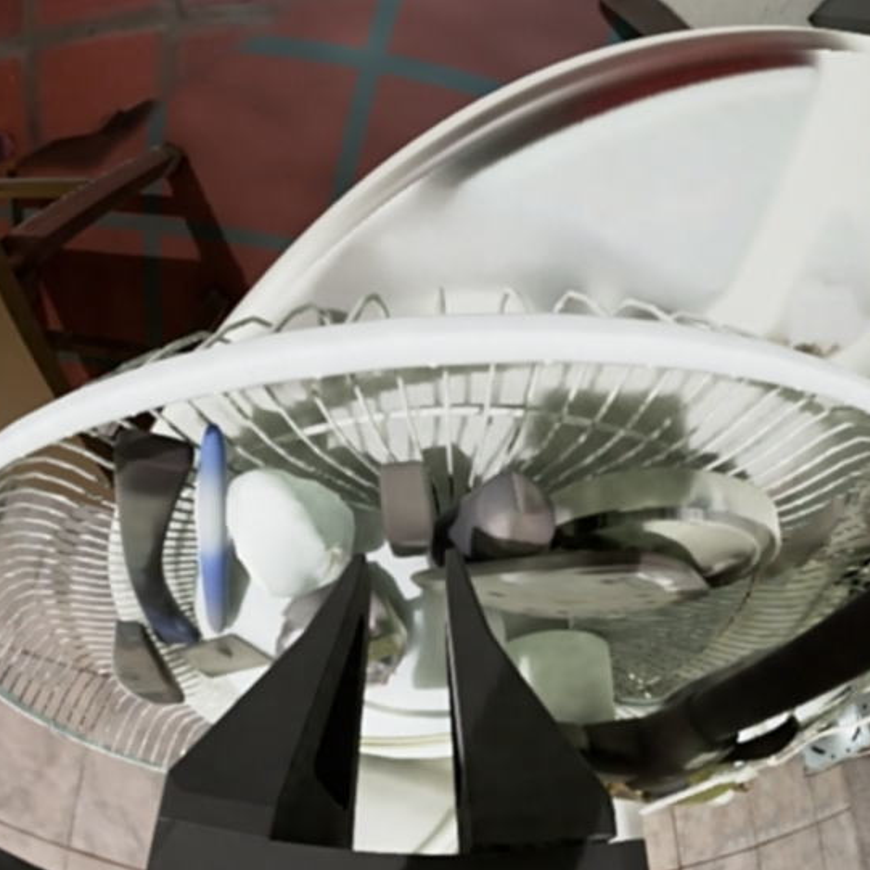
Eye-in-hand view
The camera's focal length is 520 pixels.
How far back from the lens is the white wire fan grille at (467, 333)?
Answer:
Maybe 4.8 centimetres.
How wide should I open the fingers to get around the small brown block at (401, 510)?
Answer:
Around 1.2 centimetres across.
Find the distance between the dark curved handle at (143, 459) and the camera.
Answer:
It's 10.7 centimetres away.
